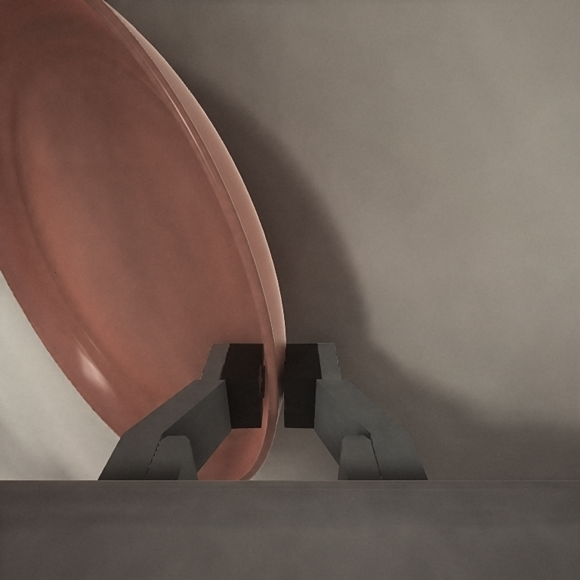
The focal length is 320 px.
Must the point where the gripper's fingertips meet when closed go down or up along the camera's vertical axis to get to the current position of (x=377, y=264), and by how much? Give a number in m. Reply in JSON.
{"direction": "up", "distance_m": 0.030}

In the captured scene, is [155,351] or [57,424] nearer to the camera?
[155,351]

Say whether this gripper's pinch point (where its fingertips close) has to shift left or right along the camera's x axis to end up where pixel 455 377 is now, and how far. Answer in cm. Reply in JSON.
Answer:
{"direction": "right", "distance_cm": 6.2}

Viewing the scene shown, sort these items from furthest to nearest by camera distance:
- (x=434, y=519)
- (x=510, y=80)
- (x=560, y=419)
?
(x=560, y=419)
(x=510, y=80)
(x=434, y=519)

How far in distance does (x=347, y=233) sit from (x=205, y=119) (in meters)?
0.055

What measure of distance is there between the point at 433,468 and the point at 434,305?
76mm

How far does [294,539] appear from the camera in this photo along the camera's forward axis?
0.040 metres

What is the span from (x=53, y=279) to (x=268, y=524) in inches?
8.23

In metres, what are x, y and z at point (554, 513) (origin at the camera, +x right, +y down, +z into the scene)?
(0.036, 0.030, 0.043)

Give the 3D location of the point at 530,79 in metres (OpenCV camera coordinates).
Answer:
(0.055, -0.048, 0.073)

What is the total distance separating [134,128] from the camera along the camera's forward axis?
0.103 metres

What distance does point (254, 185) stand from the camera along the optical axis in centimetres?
11.5

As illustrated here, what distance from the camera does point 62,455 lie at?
36.6 cm

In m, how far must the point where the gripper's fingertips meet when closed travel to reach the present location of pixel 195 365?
0.057

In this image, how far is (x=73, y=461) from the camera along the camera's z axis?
0.355 meters

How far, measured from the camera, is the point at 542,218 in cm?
8.3

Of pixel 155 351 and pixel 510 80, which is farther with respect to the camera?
pixel 155 351

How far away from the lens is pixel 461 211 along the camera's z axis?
0.090 meters

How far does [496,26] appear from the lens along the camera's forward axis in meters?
0.072

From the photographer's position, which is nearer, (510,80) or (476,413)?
(510,80)

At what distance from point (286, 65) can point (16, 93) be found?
11.8 centimetres

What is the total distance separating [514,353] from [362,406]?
0.062 metres

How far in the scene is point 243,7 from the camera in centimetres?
9.2

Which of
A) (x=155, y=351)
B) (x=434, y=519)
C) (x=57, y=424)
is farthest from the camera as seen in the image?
(x=57, y=424)

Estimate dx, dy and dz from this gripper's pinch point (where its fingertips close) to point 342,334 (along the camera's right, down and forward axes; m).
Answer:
(0.025, -0.004, 0.025)

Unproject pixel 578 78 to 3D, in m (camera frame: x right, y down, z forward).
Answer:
(0.063, -0.046, 0.070)

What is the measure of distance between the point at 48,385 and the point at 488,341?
1.134ft
